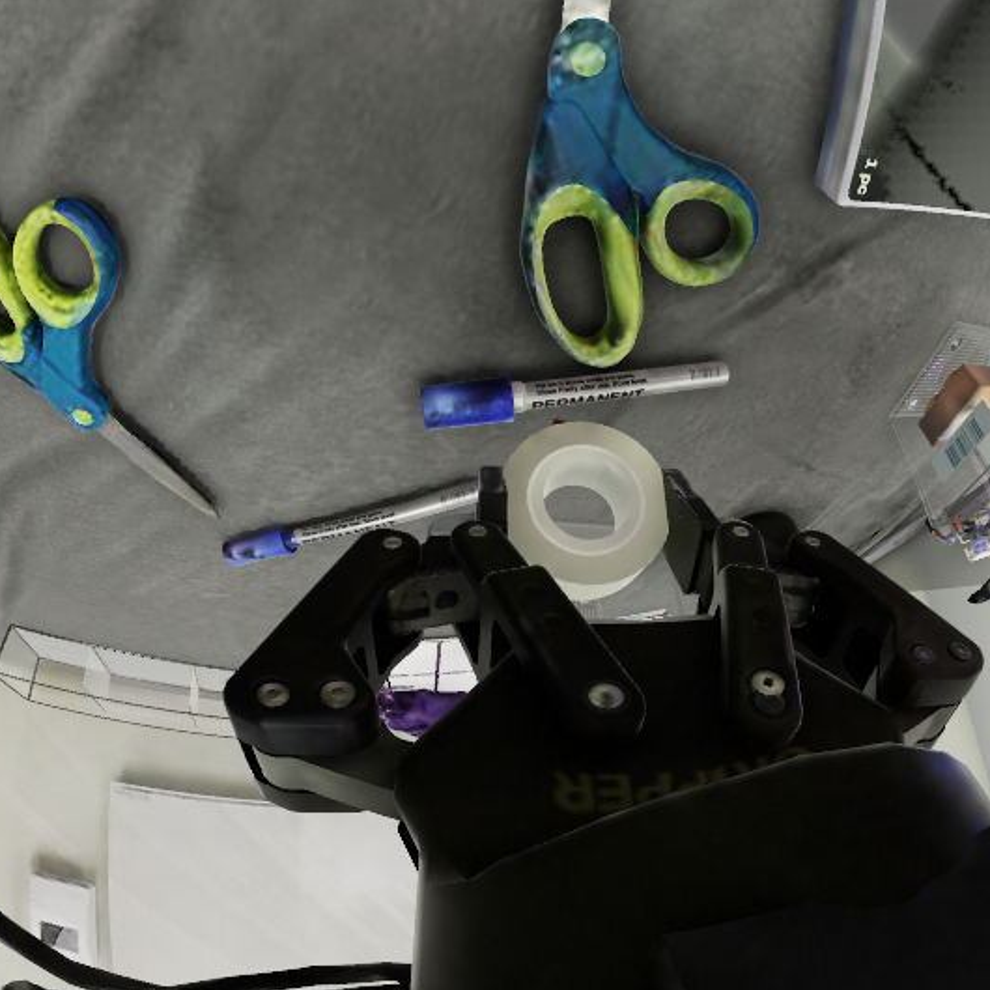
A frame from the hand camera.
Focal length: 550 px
**Question:** In order to align with the clear box located at (981,458), should the arm translate left or right?
**Answer:** right

**Question:** Is the clear box located at (981,458) still farther away than 6cm along the line the tool tip is pointing?
**Answer:** no

